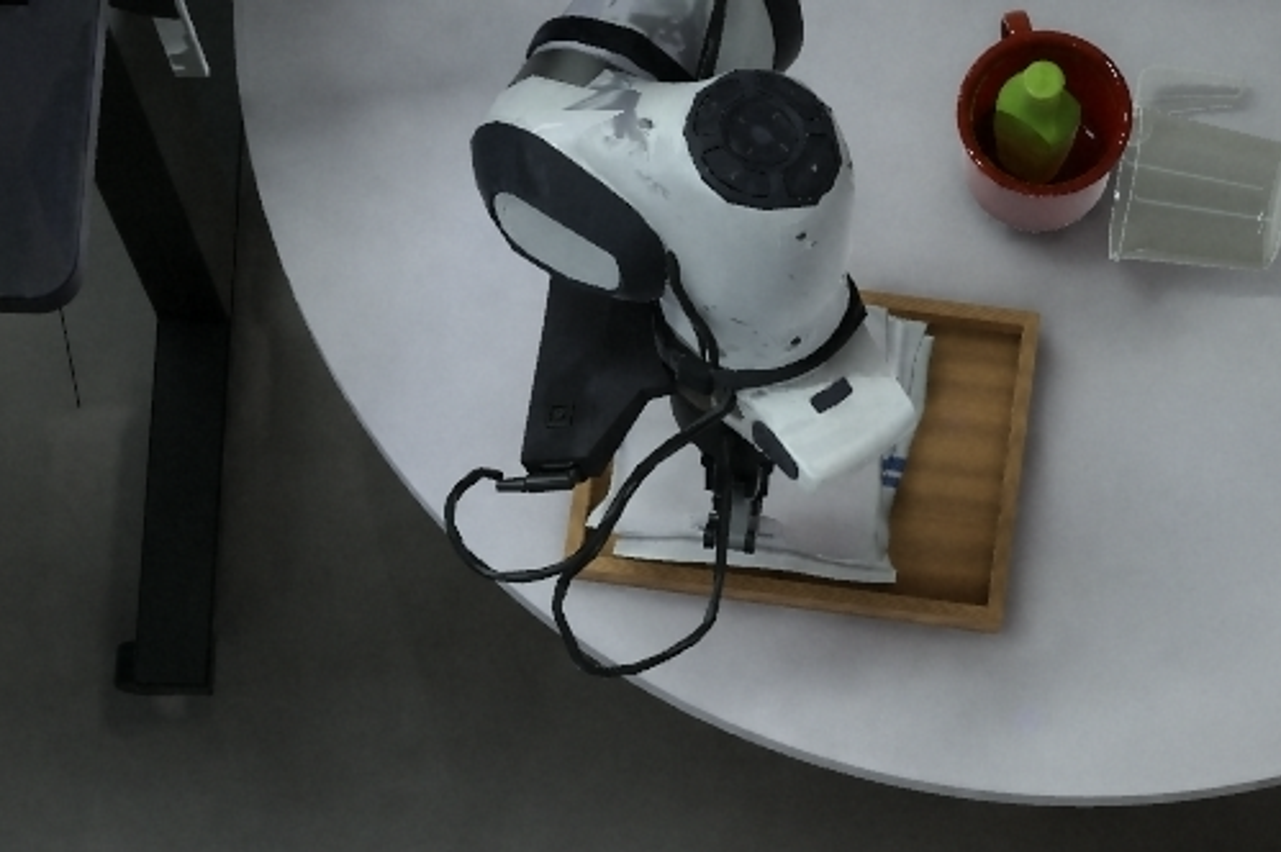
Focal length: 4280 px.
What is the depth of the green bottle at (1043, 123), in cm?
221.6
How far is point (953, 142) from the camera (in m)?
2.301
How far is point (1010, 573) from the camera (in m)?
2.245
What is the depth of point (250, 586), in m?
3.021
